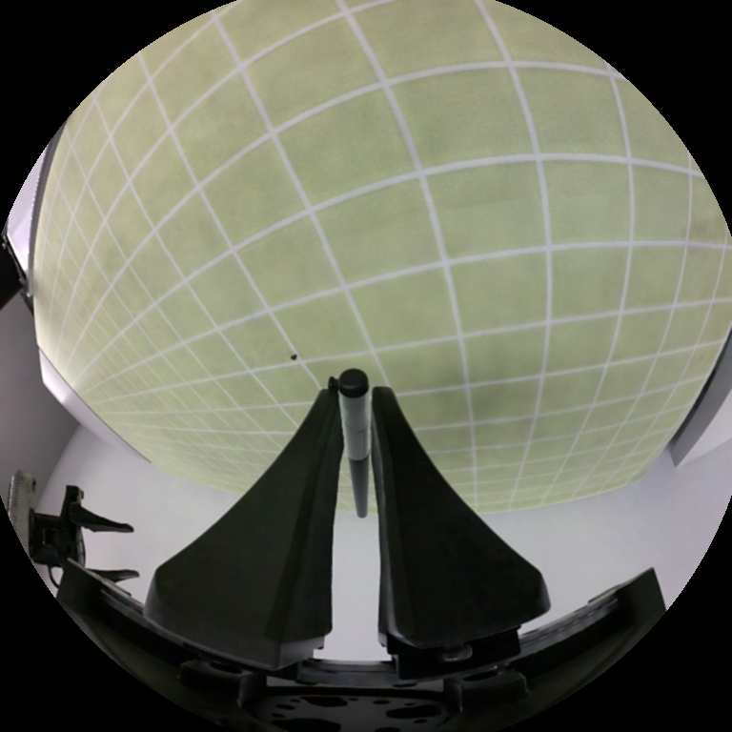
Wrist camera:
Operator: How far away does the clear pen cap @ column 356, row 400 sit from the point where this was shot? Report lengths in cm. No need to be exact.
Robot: Seen from the camera, the clear pen cap @ column 356, row 400 lies at a depth of 8 cm.
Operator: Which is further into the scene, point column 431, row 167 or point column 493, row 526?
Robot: Measured from the camera, the farther of point column 431, row 167 and point column 493, row 526 is point column 493, row 526.
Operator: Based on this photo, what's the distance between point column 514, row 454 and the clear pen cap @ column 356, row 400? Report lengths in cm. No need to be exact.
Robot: The clear pen cap @ column 356, row 400 lies at a distance from point column 514, row 454 of about 19 cm.
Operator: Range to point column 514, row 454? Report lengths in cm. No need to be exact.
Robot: Point column 514, row 454 is at a depth of 20 cm.
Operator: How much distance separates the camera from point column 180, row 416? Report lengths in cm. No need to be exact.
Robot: Point column 180, row 416 is at a depth of 28 cm.
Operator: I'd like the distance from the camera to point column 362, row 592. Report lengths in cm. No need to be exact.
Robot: Point column 362, row 592 is at a depth of 30 cm.
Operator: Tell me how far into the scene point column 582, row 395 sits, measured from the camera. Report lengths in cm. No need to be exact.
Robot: The camera is separated from point column 582, row 395 by 14 cm.
